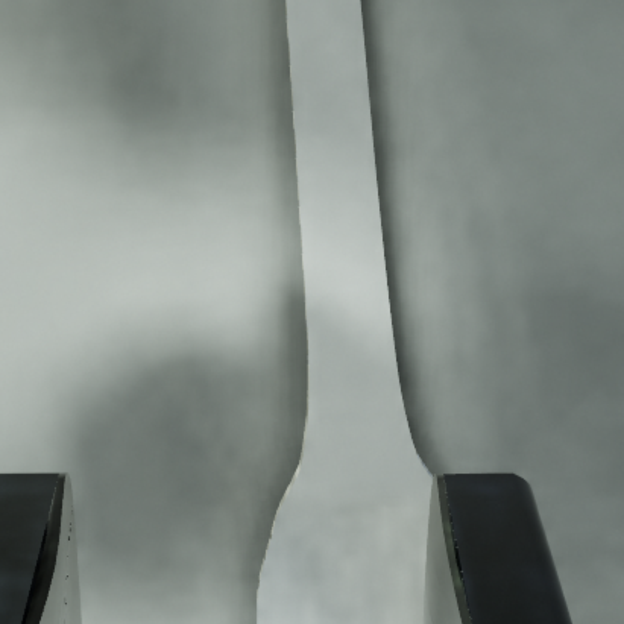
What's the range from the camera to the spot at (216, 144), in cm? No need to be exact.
Approximately 22 centimetres.
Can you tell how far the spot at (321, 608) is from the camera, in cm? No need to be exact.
About 24 centimetres.
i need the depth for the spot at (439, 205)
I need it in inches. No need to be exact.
Approximately 9 inches.
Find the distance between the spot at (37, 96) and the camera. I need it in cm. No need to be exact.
The spot at (37, 96) sits about 22 centimetres away.
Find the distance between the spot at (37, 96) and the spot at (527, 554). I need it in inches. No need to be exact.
They're about 5 inches apart.
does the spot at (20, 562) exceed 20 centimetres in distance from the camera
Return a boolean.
False
